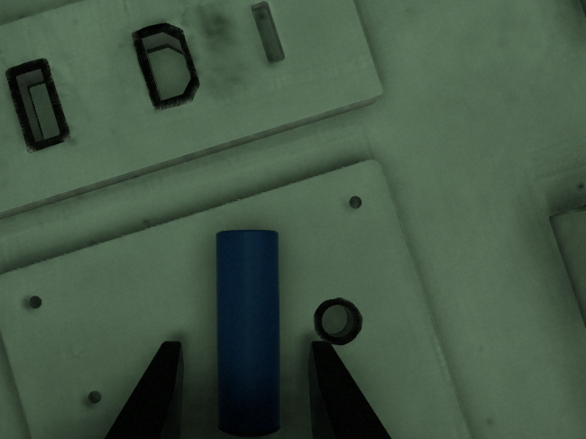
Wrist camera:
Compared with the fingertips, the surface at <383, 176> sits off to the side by 0.037 m right.
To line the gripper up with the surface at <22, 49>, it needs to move 0.061 m left.
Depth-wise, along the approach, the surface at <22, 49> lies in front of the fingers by 0.068 m.
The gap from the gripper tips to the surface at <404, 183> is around 0.069 m.
